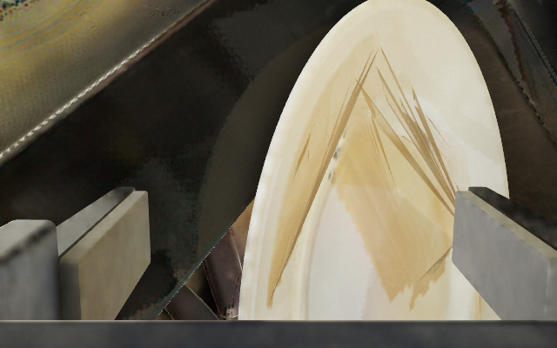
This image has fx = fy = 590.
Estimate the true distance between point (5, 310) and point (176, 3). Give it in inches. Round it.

13

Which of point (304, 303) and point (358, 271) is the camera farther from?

point (358, 271)

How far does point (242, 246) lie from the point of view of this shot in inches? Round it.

15

